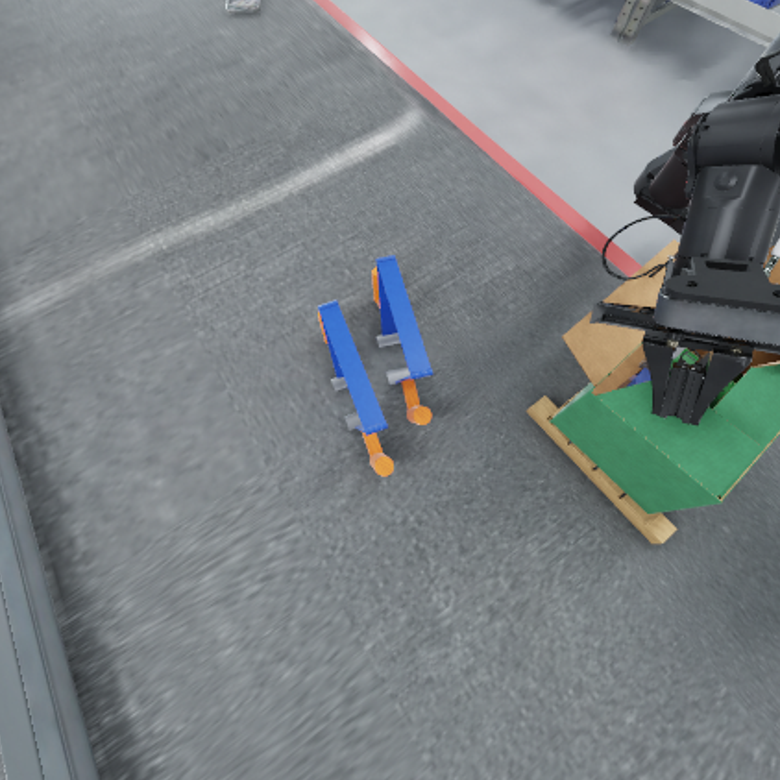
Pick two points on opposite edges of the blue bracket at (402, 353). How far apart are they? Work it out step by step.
True span ≈ 20.4 cm
Edge pixels: (376, 268), (425, 424)
Apparent span = √((425 - 376)² + (424 - 268)²) = 164 px
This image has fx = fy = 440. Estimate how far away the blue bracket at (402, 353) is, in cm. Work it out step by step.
Depth = focal length · true span / apparent span = 440 · 20.4 / 164 = 54.7 cm
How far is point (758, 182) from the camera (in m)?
0.316
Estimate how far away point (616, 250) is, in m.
0.704
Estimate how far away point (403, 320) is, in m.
0.508
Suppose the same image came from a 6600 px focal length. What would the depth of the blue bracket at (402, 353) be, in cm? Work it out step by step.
Depth = focal length · true span / apparent span = 6600 · 20.4 / 164 = 821.0 cm
